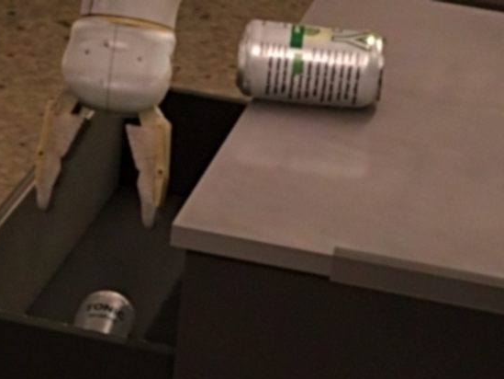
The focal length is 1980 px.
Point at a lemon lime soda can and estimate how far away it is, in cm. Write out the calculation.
Pixel: (269, 56)
Edges: (237, 57), (382, 71)
Span in pixels = √((382 − 237)² + (71 − 57)²) = 146 px
Real span ≈ 12.1 cm
Distance from the camera = focal length × real span / span in pixels = 1980 × 12.1 / 146 = 164.1 cm
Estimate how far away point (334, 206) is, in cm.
149.4
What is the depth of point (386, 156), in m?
1.59
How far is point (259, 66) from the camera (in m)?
1.64
